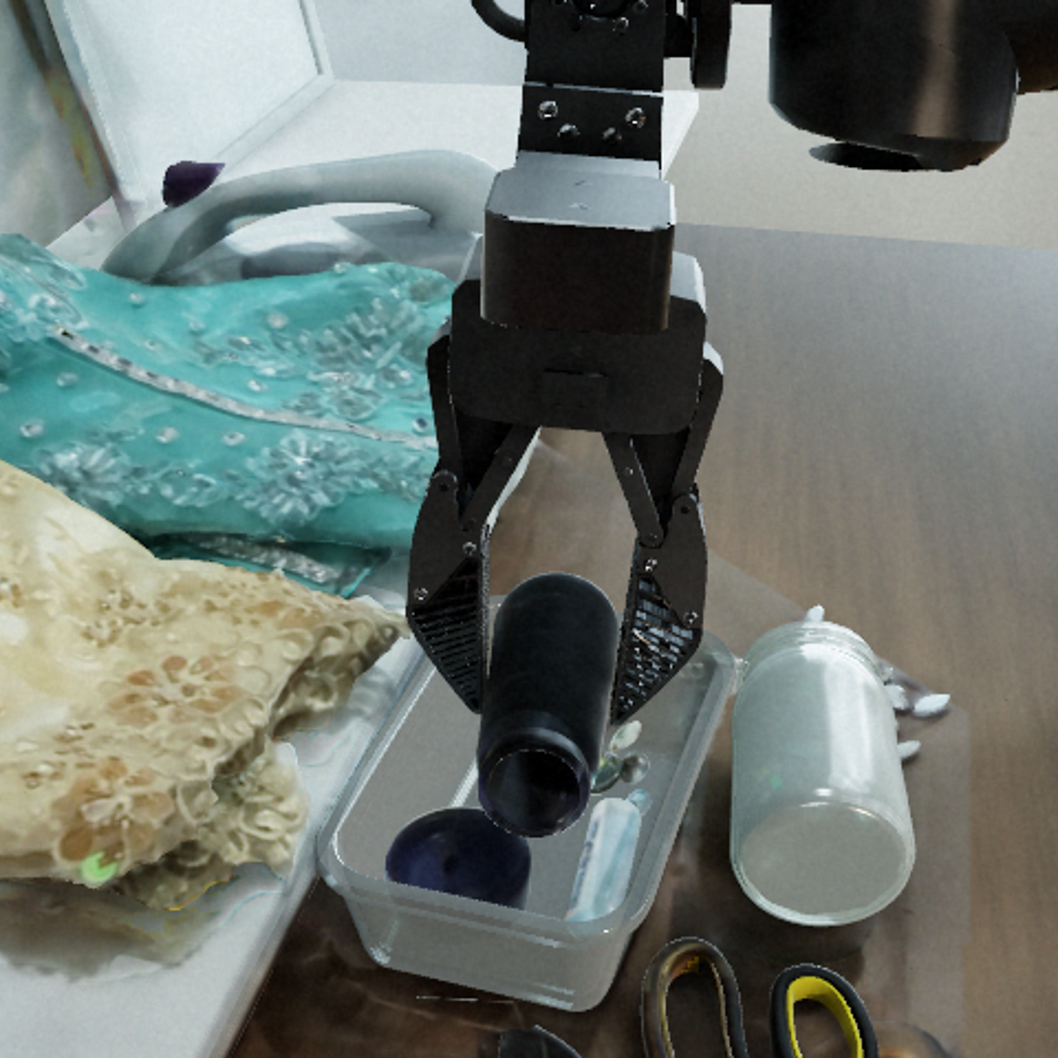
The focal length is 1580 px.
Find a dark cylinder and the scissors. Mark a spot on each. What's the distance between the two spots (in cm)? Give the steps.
Dark cylinder: pixel (565, 728), depth ≈ 51.7 cm
Scissors: pixel (697, 959), depth ≈ 56.2 cm
Offset across the image ≈ 9.8 cm
Depth offset = 56.2 - 51.7 = 4.5 cm
Distance = √(offset across the image² + depth offset²) = √(9.8² + 4.5²) = 10.8 cm
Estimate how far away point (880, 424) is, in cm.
90.4
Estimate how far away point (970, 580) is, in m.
0.778
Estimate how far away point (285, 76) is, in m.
1.201
